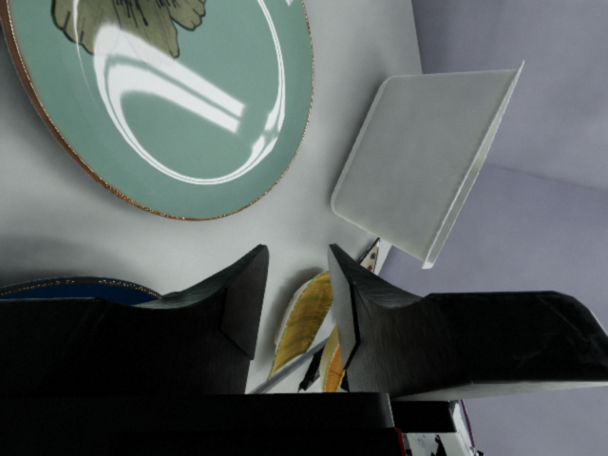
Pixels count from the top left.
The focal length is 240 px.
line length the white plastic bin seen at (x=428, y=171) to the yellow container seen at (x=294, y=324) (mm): 350
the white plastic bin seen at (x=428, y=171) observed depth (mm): 310
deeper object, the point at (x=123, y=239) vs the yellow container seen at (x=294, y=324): yellow container seen at (x=294, y=324)
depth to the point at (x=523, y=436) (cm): 77
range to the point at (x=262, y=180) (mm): 239
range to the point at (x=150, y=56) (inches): 6
